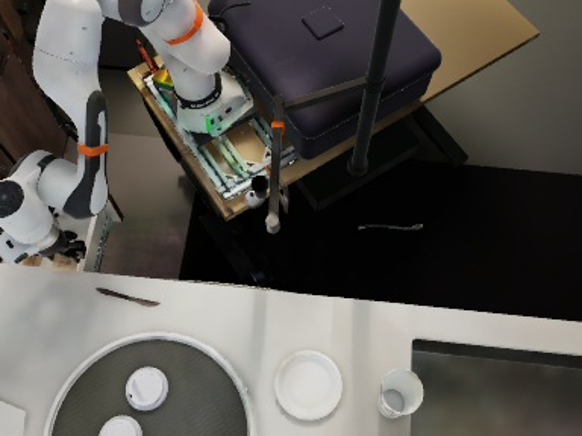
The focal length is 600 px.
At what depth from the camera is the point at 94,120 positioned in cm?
108.9

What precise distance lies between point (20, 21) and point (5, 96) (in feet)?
0.82

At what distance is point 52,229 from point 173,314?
0.35 meters

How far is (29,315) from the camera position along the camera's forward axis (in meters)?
1.40

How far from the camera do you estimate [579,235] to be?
2451mm

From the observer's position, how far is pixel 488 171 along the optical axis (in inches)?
100.86

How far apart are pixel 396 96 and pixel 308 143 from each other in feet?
0.96

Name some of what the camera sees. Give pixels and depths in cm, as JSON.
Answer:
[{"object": "white plate", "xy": [303, 379], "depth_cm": 135.2}, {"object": "round dark tray", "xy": [199, 407], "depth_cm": 130.0}, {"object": "paper cup", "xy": [400, 398], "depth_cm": 133.1}]

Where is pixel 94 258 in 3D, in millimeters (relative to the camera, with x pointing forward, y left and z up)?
(1592, 527, -108)

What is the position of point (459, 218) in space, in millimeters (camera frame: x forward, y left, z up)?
(2470, -695, -3)

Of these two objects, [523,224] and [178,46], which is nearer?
[178,46]

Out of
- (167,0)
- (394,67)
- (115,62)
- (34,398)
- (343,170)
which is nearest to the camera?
(167,0)

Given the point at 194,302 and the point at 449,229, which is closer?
the point at 194,302

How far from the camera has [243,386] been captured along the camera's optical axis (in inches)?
51.62

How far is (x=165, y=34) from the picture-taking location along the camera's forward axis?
1.31 meters

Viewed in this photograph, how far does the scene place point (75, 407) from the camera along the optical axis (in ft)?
4.25

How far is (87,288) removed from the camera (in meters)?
1.43

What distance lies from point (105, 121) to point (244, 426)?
70.0 centimetres
